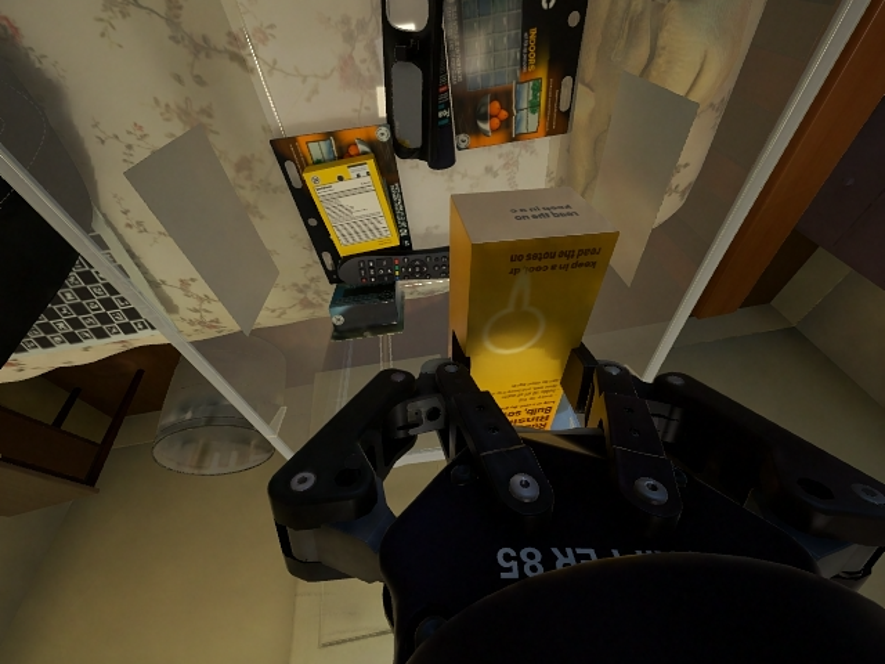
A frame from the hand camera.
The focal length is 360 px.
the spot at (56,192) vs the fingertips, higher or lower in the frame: Higher
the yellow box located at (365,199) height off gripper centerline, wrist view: Up by 5.1 cm
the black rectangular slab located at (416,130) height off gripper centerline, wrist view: Up by 12.0 cm
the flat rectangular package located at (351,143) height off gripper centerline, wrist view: Up by 10.9 cm
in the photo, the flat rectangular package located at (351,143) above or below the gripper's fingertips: Above
